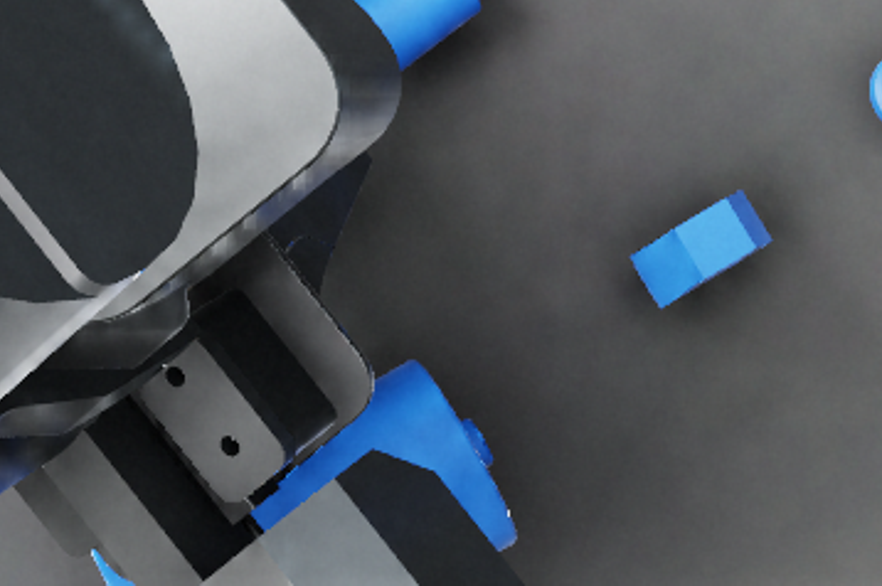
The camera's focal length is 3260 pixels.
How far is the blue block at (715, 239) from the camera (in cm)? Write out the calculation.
True span ≈ 2.1 cm
Edge pixels: (643, 282), (756, 215)
Span in pixels = √((756 − 643)² + (282 − 215)²) = 131 px
Depth = focal length × true span ÷ span in pixels = 3260 × 2.1 ÷ 131 = 52.3 cm
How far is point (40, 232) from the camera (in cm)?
31.1
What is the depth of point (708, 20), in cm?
54.8
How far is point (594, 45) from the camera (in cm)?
54.5
